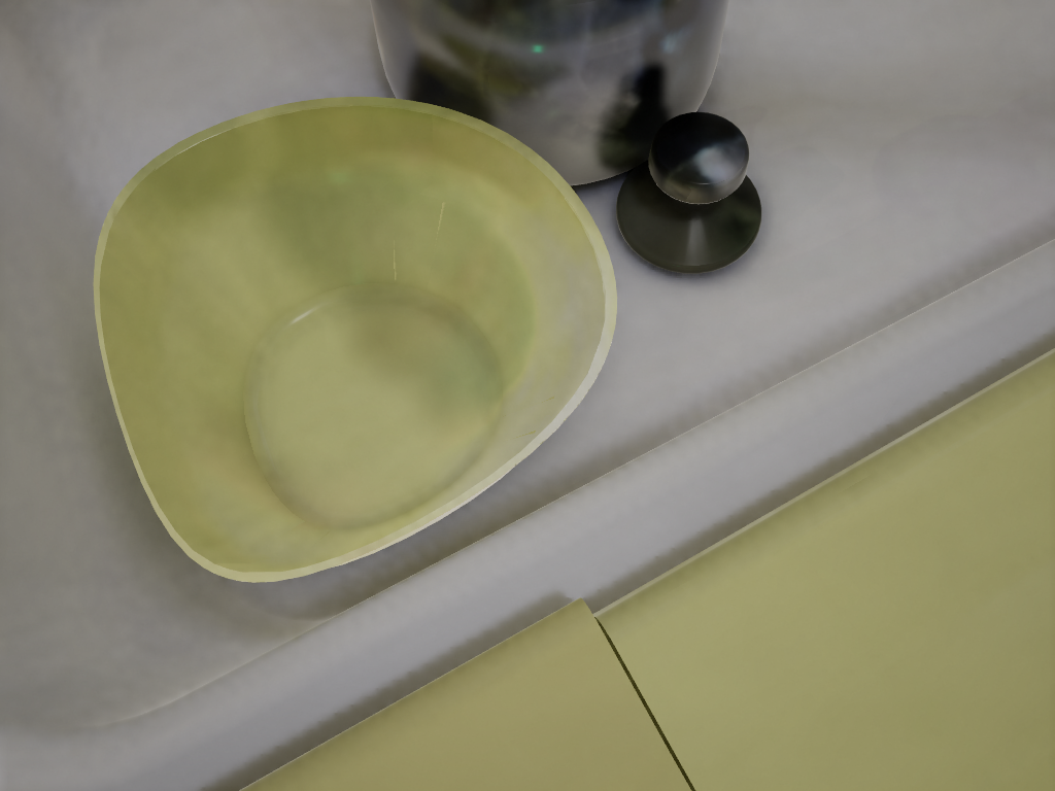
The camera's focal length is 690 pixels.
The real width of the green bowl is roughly one hundred eighty-eight millimetres.
